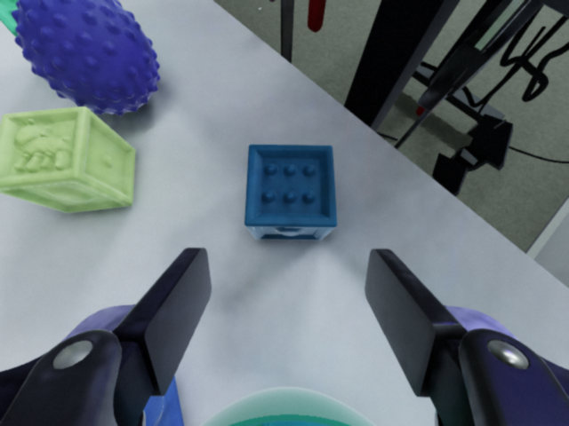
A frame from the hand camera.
range to the dark blue cube at 290,180 - 5.4 in
range to the light green cube at 90,167 - 5.9 in
range to the purple ball at 85,69 - 5.9 in
range to the spot at 262,206 - 5.3 in
range to the spot at 98,203 - 7.0 in
